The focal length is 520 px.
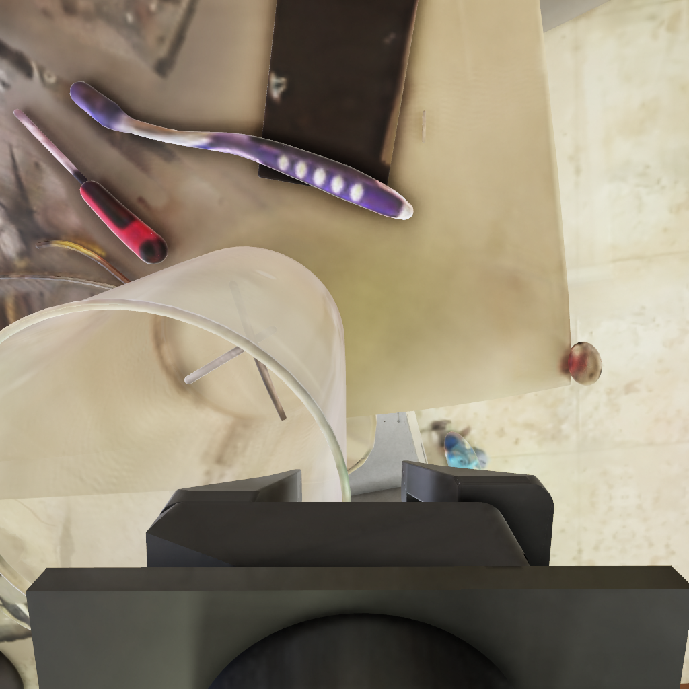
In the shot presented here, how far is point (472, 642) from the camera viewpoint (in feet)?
0.266

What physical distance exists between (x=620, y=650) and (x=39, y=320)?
16.8cm

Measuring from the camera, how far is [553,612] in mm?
80

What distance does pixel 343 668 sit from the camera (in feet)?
0.229

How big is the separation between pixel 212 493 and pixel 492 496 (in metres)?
0.059

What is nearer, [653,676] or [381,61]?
[653,676]

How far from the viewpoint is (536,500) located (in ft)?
0.355

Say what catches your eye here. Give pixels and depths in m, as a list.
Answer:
- thin brown-grey rod (262, 371): 0.326 m

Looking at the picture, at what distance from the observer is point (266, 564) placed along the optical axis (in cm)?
9.3

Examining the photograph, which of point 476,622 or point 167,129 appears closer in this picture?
point 476,622

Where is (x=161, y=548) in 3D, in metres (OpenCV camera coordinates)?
(-0.034, 0.038, 0.097)

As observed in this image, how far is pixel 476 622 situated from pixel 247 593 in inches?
1.40

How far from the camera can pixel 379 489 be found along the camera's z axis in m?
0.989

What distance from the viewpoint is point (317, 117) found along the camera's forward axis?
10.85 inches

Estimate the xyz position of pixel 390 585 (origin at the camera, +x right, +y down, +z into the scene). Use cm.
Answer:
(0.7, 3.7, 8.0)

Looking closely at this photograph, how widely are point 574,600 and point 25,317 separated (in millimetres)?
164

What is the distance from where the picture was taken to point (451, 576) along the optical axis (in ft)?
0.270
